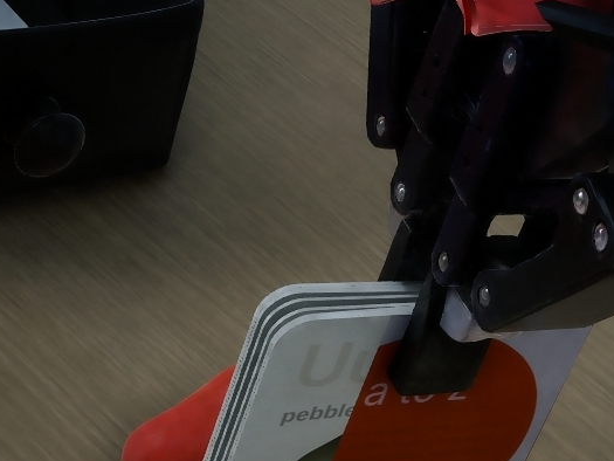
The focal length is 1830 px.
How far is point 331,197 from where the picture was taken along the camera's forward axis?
659 mm

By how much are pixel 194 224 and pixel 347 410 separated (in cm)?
17.8

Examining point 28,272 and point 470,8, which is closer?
point 470,8

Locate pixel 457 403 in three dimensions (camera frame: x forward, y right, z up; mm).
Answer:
(473, 39, -45)

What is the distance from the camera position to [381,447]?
474mm

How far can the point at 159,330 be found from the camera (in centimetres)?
57.6

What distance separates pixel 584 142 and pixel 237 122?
0.314 m

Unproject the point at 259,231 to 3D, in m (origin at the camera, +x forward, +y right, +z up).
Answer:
(0.631, -0.016, 0.000)

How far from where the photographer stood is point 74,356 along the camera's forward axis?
556 millimetres

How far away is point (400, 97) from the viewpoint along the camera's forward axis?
1.465 feet

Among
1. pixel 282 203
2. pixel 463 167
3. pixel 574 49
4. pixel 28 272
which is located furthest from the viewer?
pixel 282 203

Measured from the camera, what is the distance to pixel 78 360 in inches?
21.86

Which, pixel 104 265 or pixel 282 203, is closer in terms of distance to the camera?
pixel 104 265

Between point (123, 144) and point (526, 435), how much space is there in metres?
0.193

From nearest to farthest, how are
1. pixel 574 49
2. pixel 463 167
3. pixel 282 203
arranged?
pixel 574 49
pixel 463 167
pixel 282 203

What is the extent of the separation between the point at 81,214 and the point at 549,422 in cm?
16.9

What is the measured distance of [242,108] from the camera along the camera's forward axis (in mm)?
688

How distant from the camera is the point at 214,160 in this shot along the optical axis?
656 millimetres

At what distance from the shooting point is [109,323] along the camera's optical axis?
0.572m

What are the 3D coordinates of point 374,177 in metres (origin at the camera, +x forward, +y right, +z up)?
(0.677, 0.025, 0.020)

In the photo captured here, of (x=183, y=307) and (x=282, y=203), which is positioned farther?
(x=282, y=203)

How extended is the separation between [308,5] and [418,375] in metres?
0.340

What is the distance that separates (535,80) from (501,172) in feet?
0.081
